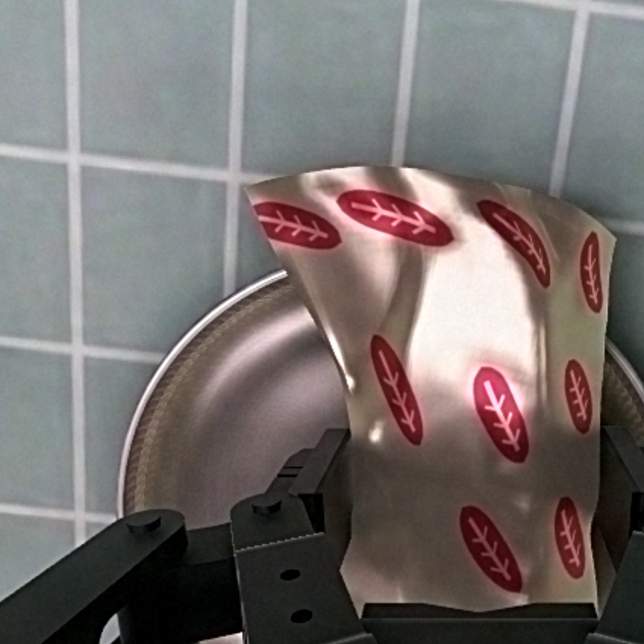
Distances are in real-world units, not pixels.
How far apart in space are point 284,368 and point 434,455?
0.167 ft

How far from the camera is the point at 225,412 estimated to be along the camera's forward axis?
0.17m

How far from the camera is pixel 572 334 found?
127mm

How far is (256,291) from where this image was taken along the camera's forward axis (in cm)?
15.6

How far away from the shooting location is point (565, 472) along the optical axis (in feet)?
0.42

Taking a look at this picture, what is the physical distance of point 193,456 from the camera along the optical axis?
6.95 inches

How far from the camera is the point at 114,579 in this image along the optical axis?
9.8 centimetres

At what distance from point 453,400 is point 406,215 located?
0.127 ft

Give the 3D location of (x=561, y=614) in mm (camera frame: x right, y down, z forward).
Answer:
(32, 38, 78)

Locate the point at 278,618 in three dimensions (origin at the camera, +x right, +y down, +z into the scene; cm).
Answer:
(-0.4, 3.4, 7.5)

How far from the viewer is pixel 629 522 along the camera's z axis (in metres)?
0.11

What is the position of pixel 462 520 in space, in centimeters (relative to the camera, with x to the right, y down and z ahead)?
(3.2, 4.2, 13.3)

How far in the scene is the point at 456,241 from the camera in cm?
12.5

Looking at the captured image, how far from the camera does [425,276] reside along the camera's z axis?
0.420ft
